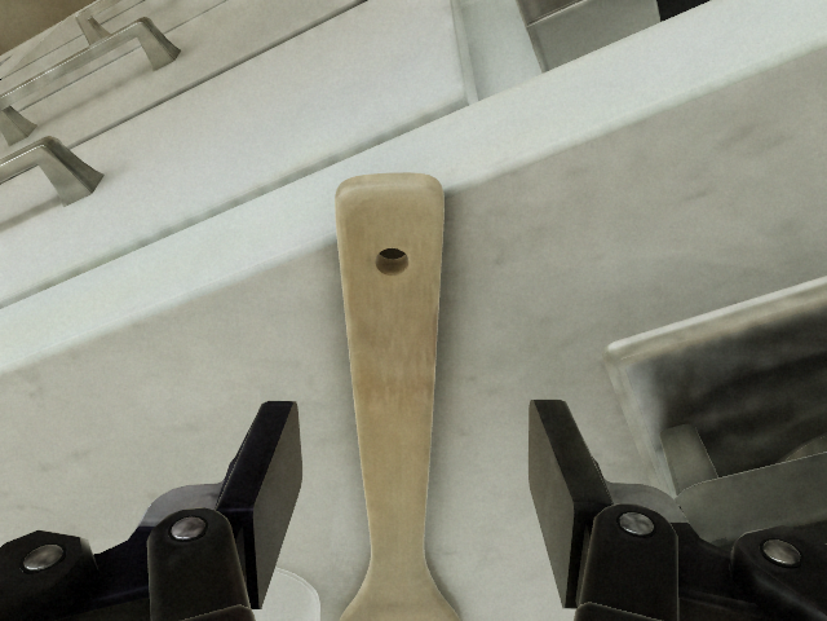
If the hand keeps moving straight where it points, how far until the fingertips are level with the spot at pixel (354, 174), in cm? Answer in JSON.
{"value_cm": 5.8}

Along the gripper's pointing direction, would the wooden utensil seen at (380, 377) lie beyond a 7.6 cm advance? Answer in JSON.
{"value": false}

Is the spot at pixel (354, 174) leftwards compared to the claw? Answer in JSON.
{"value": true}

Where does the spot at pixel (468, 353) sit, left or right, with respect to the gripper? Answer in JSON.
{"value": "right"}

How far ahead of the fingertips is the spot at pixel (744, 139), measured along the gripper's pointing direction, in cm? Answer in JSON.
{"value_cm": 2.8}

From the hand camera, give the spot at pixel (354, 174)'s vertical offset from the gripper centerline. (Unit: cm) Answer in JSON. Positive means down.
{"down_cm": -4.5}

